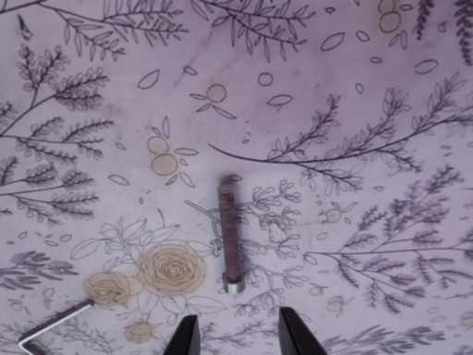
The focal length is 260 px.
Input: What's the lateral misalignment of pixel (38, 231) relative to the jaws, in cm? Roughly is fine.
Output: 10 centimetres to the left to line up with pixel (38, 231).
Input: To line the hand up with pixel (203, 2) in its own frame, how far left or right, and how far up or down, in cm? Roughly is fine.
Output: The in-plane displacement from the gripper axis to pixel (203, 2) amounts to 1 centimetre to the left and 11 centimetres up.
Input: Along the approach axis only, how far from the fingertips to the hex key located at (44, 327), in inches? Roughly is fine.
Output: Something like 2 inches.
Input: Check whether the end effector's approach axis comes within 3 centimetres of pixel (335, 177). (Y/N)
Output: N
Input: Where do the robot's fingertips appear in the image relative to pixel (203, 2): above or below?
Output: In the image, the robot's fingertips are below pixel (203, 2).
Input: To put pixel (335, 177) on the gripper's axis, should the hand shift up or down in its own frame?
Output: For pointing at pixel (335, 177), the required vertical shift in the gripper frame is up.
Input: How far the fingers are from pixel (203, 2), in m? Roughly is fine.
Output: Roughly 0.12 metres.
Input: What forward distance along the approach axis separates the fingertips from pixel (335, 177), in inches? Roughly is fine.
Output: Approx. 2 inches.
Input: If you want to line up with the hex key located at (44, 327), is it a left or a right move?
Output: Left.
